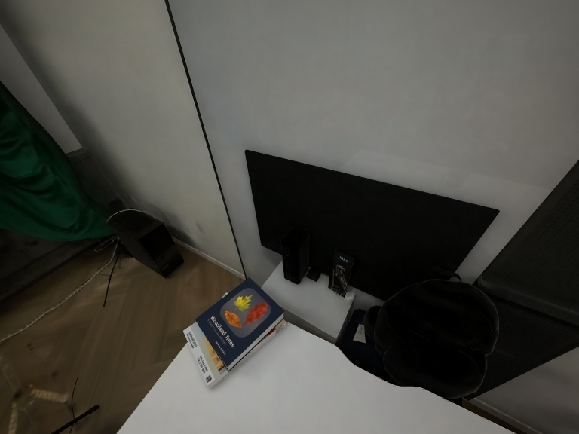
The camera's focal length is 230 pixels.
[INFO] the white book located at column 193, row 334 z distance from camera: 78cm.
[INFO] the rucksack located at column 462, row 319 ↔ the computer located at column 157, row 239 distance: 178cm.
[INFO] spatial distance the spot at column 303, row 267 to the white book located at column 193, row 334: 54cm.
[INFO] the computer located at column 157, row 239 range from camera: 165cm.
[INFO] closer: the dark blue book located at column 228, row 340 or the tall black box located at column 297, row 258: The dark blue book.
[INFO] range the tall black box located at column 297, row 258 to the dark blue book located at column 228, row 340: 42cm.
